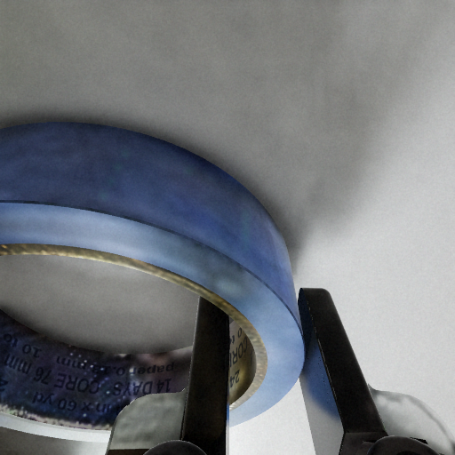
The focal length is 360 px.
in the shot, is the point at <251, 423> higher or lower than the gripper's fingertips lower
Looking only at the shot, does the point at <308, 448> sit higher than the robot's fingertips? no
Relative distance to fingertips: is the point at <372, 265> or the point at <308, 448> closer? point at <372, 265>
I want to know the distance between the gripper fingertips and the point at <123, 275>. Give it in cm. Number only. 3.9
